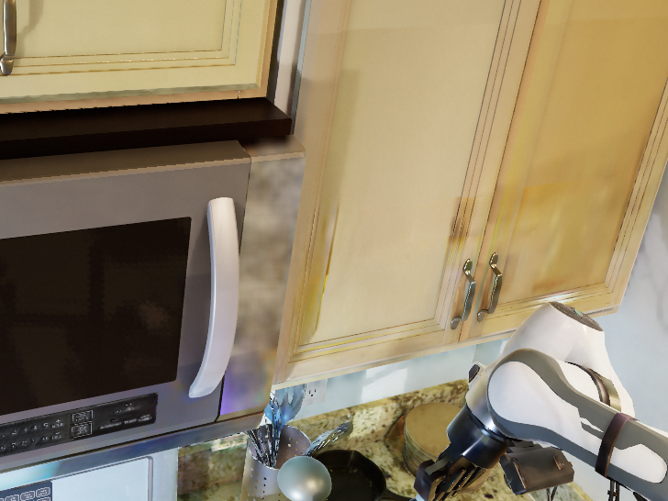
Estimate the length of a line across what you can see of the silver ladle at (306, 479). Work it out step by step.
Real span ≈ 9.0 cm
Opposite edges: (277, 479), (331, 479)
Apparent span = 331 − 277 = 54 px
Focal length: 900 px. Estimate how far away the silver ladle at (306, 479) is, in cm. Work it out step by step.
Distance = focal length × real span / apparent span = 900 × 9.0 / 54 = 150.0 cm
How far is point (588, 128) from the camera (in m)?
1.342
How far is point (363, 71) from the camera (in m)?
1.119
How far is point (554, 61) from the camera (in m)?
1.249
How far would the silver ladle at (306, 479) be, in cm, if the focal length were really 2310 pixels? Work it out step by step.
Distance = focal length × real span / apparent span = 2310 × 9.0 / 54 = 385.0 cm
